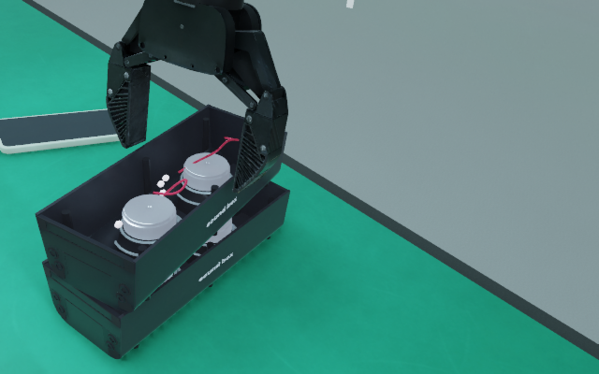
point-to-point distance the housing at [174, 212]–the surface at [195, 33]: 0.146m
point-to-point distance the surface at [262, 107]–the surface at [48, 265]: 0.217m
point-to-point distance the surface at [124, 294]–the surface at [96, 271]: 0.026m
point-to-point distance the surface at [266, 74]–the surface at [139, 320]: 0.214m
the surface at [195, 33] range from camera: 0.394m
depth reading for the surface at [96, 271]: 0.401m
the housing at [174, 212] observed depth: 0.454m
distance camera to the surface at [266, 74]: 0.402m
